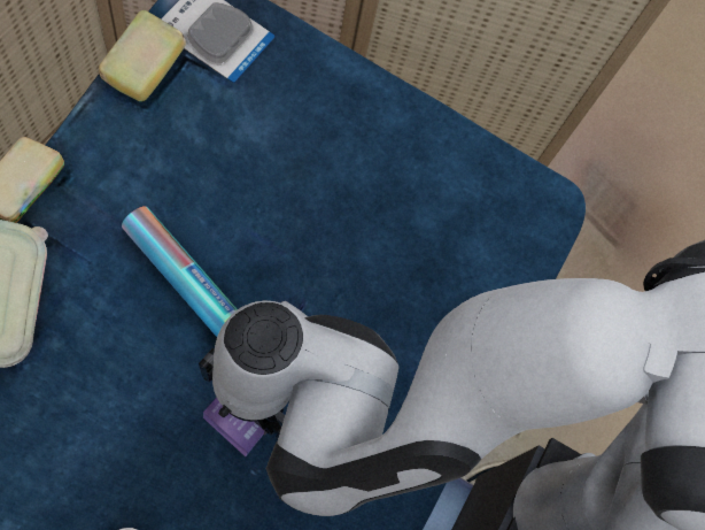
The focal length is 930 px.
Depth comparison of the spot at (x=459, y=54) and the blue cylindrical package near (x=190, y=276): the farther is the spot at (x=459, y=54).
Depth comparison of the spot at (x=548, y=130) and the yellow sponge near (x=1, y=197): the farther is the spot at (x=548, y=130).
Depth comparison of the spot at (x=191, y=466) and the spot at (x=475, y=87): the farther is the spot at (x=475, y=87).
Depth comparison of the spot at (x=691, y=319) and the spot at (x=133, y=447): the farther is the spot at (x=133, y=447).
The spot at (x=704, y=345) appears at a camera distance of 2 feet.
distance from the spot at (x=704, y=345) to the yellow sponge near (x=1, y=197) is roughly 3 feet
